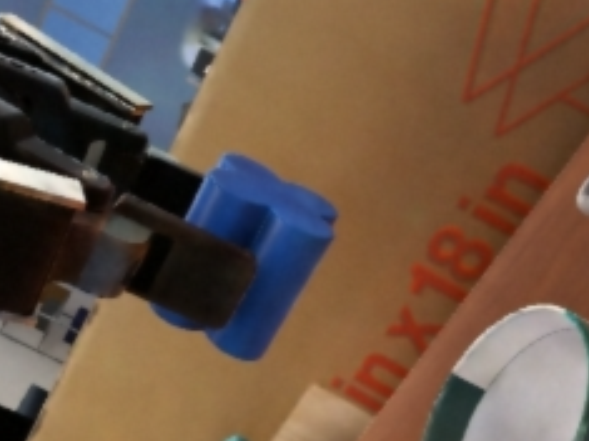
As seen in the photo, which lies farther from the camera: the spot at (68, 422) or the spot at (562, 342)?
=> The spot at (68, 422)
What depth would a depth sensor at the camera report for the spot at (344, 166)? In cm, please. A rough figure will do. Write numbers in words.
=> Thirty-eight centimetres
what is the distance from camera to the blue block near (294, 216) minus the distance to the spot at (46, 241)
In cm, please. A rough figure will do. Write numbers in words.
=> Four centimetres
How far back is the spot at (404, 239) relative to the spot at (93, 149), as seen by the camera? In cm, please. A rough figure will do. Write numbers in words.
=> Seventeen centimetres
Find the distance between the spot at (286, 111) and the camera. In cm, please. A rough figure will do. Write numbers in words.
=> Thirty-eight centimetres
Could you work out the distance between the blue block near (294, 216) and the spot at (68, 422)? In cm, please. A rough figure will do. Write numbers in words.
=> Thirty-three centimetres
